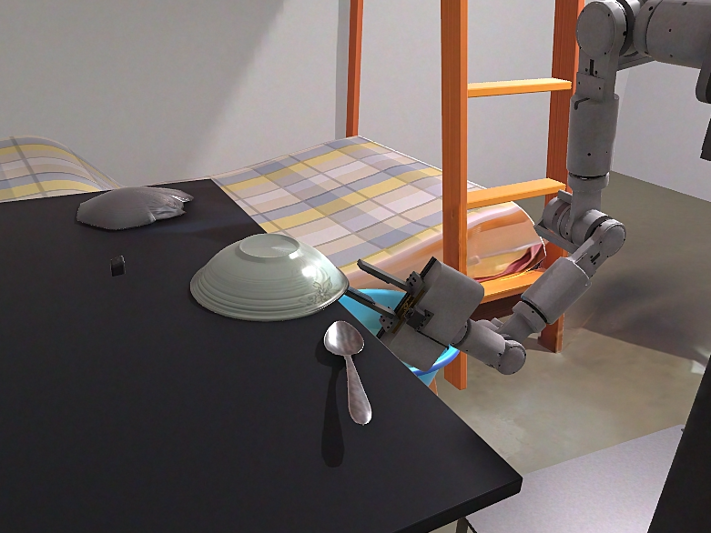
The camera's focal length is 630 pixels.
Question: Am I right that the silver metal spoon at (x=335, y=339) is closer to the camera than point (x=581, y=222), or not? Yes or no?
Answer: Yes.

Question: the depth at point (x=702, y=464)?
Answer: 85.7 cm.

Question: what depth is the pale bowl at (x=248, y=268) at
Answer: 77.9 cm.

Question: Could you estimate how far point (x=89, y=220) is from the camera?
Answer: 100.2 cm.

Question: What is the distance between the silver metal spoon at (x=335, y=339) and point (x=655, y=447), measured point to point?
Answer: 85.8 cm.

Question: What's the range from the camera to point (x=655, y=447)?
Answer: 123.5 cm.

